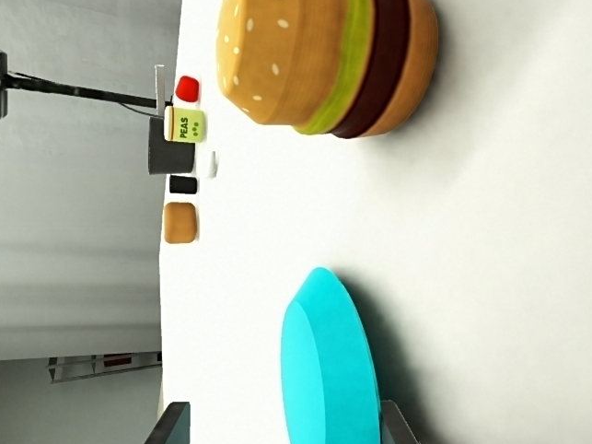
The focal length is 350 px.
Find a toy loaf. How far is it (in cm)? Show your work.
Location: (175, 227)
Endpoints: (179, 201), (179, 243)
Span in pixels = 243 - 201 = 42 px
Physical span ≈ 6.4 cm
Distance from the camera = focal length · physical span / span in pixels = 350 · 6.4 / 42 = 53.3 cm
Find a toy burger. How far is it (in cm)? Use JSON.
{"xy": [273, 7], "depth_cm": 8.7}
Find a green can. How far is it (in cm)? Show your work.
Location: (177, 119)
Endpoints: (165, 123), (205, 126)
Span in pixels = √((205 - 165)² + (126 - 123)²) = 40 px
Physical span ≈ 5.1 cm
Distance from the camera = focal length · physical span / span in pixels = 350 · 5.1 / 40 = 44.6 cm
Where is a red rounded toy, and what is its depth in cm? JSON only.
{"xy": [186, 92], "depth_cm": 52.2}
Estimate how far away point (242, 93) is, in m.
0.100
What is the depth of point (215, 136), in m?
0.418
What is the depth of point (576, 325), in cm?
7.2
